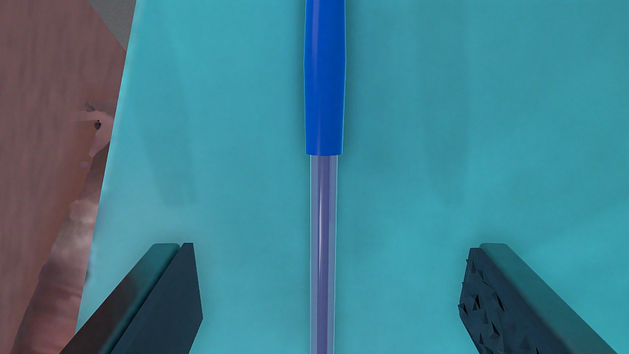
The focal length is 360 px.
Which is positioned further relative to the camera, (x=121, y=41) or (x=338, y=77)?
(x=121, y=41)

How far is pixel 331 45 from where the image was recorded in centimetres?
7.5

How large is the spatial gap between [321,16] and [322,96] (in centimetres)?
1.6

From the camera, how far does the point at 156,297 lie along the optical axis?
6.0 centimetres

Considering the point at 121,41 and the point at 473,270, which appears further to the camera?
the point at 121,41

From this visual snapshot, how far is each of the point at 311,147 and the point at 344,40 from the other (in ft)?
0.08

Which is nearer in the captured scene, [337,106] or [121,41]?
[337,106]

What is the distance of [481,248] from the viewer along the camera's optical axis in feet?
0.25

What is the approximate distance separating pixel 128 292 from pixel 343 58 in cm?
6.1

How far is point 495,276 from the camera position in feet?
0.22

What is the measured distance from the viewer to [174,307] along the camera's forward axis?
6.7 centimetres

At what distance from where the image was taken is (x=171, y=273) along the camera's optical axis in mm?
66

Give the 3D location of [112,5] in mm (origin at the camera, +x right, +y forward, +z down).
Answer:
(-459, 816, -389)

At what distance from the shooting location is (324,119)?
78mm

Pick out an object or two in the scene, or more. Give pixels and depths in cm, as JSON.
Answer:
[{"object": "blue pen", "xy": [324, 193], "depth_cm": 8.3}]

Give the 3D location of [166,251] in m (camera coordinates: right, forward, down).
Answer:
(-0.030, 0.074, 0.015)

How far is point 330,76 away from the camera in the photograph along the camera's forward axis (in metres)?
0.08

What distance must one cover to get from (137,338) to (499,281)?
0.200 ft
